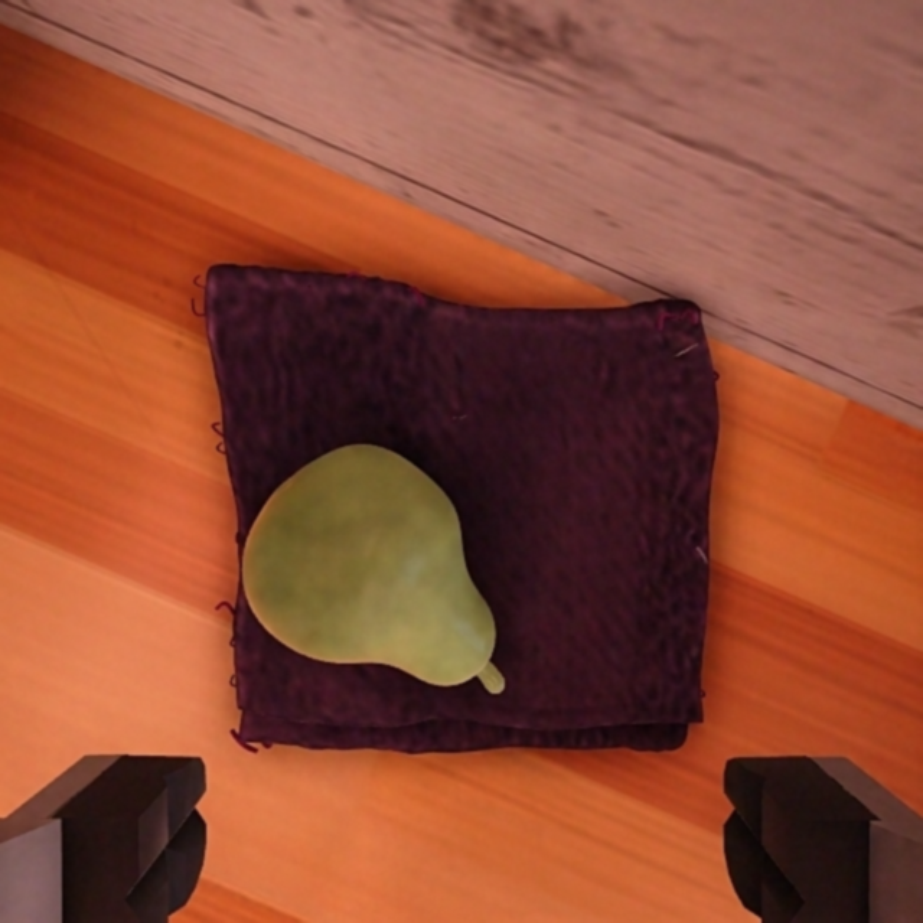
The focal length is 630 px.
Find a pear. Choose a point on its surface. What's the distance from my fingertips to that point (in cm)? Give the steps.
Where the fingertips would meet: at (464, 802), depth: about 8.6 cm
Pear: at (315, 553), depth: about 9.5 cm
Ahead = object depth - fingertip depth = 9.5 - 8.6 = 0.9 cm
Right of the fingertips: about -2.2 cm
Down from the fingertips: about -3.3 cm
Distance = sqrt(ahead^2 + right^2 + down^2) = sqrt(0.9^2 + (-2.2)^2 + (-3.3)^2) = 4.1 cm
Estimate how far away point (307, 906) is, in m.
0.15
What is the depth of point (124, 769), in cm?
7.8
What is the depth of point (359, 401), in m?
0.13
